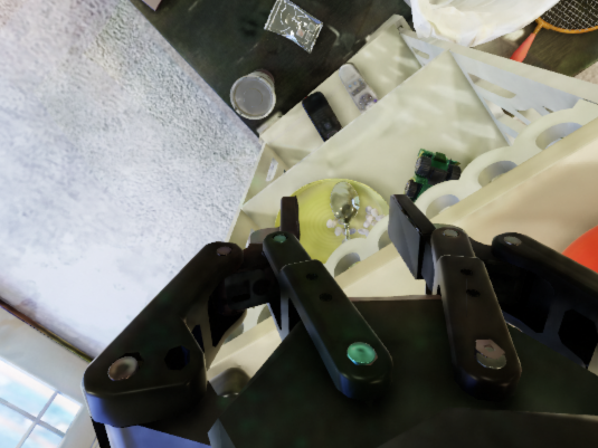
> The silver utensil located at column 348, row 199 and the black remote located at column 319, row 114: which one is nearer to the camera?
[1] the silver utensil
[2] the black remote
[1]
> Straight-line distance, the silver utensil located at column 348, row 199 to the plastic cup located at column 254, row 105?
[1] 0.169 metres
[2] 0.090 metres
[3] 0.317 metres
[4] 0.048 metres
[3]
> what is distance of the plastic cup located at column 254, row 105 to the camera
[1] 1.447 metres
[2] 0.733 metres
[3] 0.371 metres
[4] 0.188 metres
[2]
